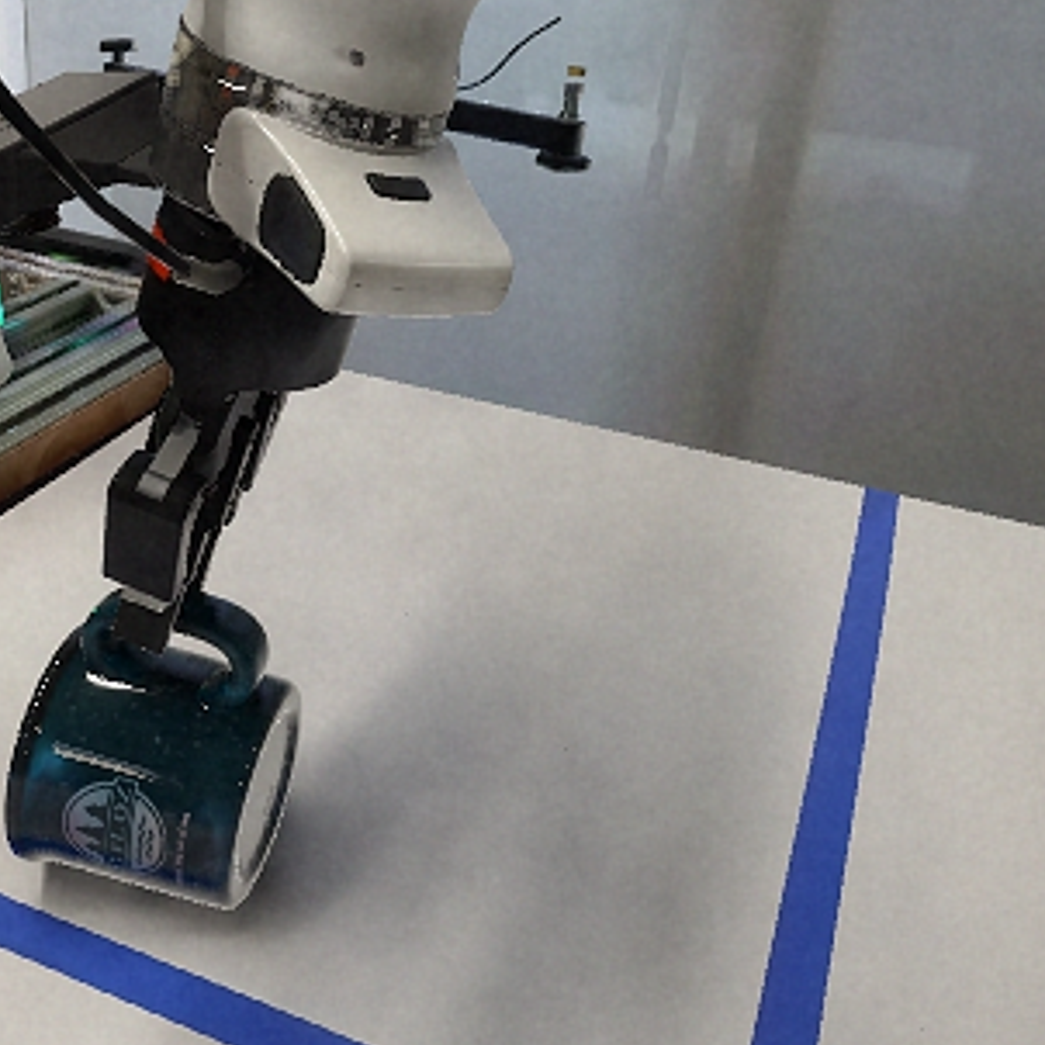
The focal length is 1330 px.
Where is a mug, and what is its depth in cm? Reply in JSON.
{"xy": [98, 790], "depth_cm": 51.2}
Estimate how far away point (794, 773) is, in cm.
66.4
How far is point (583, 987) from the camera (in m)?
0.532
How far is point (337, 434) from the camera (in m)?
0.982
